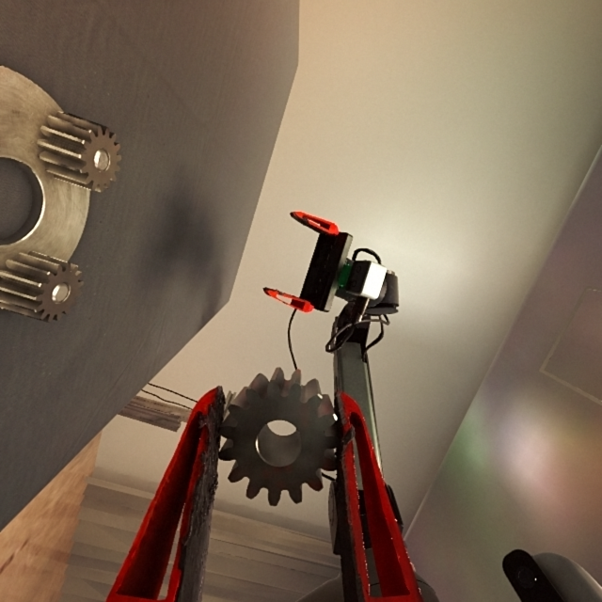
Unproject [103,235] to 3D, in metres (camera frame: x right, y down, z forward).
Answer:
(-0.187, -0.062, 0.282)

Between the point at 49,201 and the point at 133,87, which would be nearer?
the point at 49,201

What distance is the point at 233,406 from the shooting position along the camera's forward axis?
10.2cm

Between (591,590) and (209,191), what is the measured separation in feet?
2.358

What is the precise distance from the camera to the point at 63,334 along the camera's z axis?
0.270 meters

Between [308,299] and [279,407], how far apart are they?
30.4 cm

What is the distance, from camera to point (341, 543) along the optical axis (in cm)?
8.7

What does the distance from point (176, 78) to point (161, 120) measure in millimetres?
49

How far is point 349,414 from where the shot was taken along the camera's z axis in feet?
0.348

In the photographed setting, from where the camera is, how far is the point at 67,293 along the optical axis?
0.207 metres

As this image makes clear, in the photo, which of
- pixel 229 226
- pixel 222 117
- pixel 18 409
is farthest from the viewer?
pixel 229 226

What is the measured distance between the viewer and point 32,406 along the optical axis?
0.855 ft

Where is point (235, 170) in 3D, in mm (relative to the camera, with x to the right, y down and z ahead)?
(-147, -294, 671)

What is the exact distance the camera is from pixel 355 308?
366 mm

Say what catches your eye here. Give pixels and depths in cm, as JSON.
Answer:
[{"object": "metal gear", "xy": [269, 463], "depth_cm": 10.1}]

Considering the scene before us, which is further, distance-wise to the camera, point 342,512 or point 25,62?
point 25,62

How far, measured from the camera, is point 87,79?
8.20 inches

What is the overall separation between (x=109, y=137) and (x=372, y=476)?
0.248 metres
